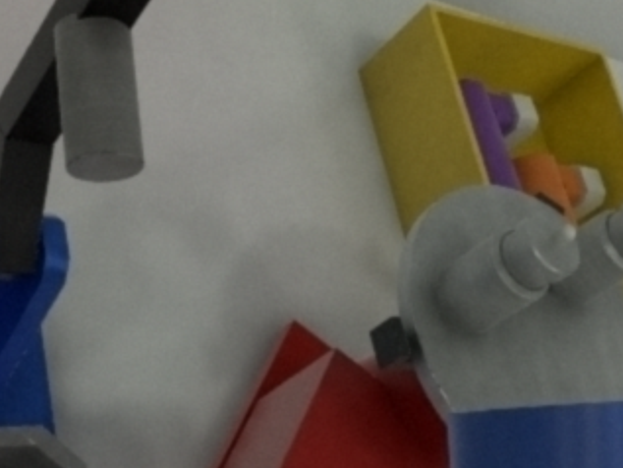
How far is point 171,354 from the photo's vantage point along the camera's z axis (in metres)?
0.388

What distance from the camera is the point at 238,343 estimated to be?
0.406m

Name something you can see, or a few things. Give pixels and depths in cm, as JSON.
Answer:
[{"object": "canister", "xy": [490, 295], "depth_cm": 29.7}]

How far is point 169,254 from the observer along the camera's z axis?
408 millimetres

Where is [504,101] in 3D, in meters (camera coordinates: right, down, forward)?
(0.093, -0.064, 0.520)

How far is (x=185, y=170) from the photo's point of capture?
43.2cm

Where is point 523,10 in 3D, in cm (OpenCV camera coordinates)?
(12.1, -12.7, 61.9)

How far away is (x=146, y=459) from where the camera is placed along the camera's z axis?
0.363 meters

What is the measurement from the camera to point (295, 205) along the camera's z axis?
45.6cm

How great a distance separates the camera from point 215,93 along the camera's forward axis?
0.460 meters

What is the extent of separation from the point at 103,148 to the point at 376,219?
265mm

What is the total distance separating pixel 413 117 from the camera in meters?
0.482
